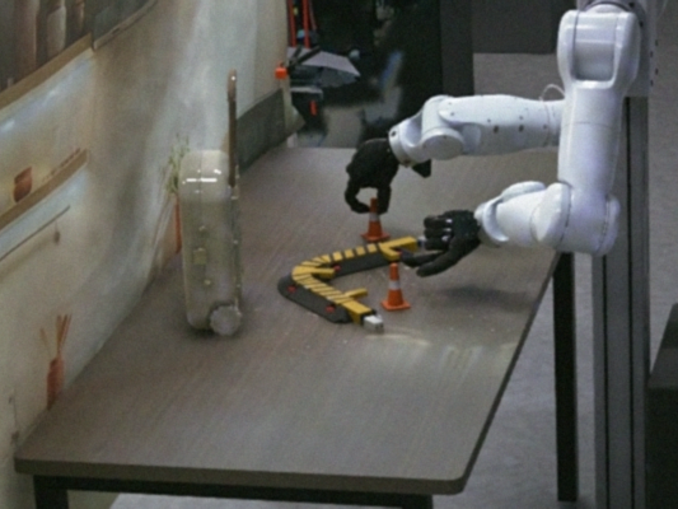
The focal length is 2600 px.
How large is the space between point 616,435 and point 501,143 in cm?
56.4

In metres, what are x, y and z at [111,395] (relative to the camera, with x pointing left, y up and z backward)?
(0.367, -0.227, -4.191)

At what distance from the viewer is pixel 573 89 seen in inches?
161.02

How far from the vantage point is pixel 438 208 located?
500.2cm

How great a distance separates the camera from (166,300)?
4.59 m

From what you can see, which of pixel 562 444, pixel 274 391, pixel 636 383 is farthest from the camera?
pixel 562 444

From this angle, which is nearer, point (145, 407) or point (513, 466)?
point (145, 407)

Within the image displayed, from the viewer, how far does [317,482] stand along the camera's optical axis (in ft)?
12.69

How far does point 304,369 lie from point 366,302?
0.32 meters

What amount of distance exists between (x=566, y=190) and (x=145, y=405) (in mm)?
752

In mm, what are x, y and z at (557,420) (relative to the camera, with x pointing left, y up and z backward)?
(-455, -345, -5402)

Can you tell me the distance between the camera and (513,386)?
19.911ft

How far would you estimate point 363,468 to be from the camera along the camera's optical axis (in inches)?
152.37

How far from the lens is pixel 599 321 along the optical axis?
4.49m

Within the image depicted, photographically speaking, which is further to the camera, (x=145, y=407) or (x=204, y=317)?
(x=204, y=317)

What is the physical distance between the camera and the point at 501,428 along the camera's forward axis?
5.84 m

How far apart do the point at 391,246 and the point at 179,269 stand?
388 mm
